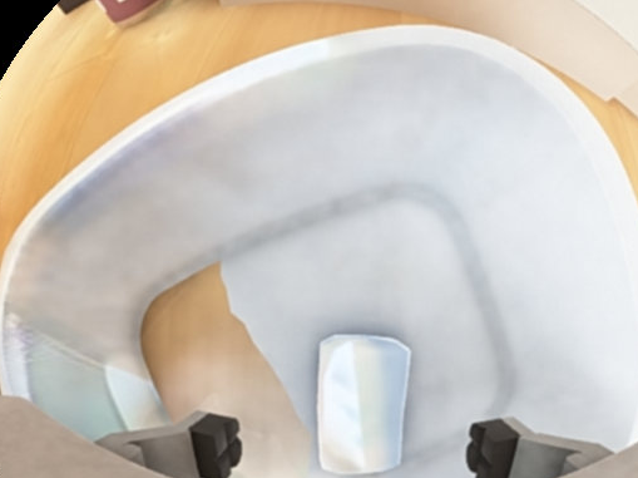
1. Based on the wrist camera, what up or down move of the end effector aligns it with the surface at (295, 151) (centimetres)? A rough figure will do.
Up: 12cm
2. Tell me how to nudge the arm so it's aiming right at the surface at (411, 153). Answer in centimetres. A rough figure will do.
Right: 3cm; up: 13cm
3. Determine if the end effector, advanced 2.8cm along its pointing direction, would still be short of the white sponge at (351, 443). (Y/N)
Y
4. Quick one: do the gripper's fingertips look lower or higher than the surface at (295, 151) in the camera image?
Lower
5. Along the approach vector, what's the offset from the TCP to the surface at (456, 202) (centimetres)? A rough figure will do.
9cm
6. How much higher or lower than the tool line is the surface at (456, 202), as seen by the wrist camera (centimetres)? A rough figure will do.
Up: 11cm
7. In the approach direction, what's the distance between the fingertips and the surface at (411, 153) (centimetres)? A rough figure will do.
7cm
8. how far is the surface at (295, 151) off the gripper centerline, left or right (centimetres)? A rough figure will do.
Left: 3cm
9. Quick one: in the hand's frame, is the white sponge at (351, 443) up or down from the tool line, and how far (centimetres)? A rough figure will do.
Down: 4cm
